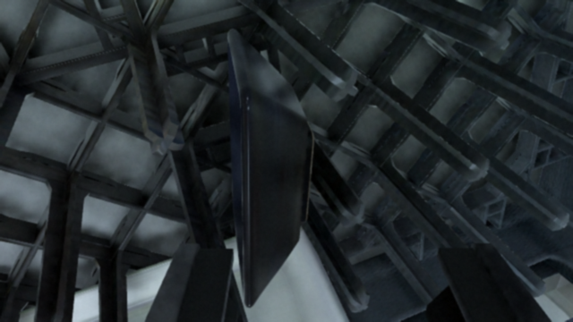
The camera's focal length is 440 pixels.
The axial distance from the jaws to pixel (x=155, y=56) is 7.2 centimetres.
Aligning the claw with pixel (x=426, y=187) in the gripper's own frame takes 8.1 centimetres to the right and 7.8 centimetres down.
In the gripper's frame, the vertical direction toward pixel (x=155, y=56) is up.
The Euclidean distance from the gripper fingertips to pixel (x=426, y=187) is 20.3 centimetres.
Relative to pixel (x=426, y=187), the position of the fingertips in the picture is lower.
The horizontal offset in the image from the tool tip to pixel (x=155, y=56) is 5.6 centimetres to the left.
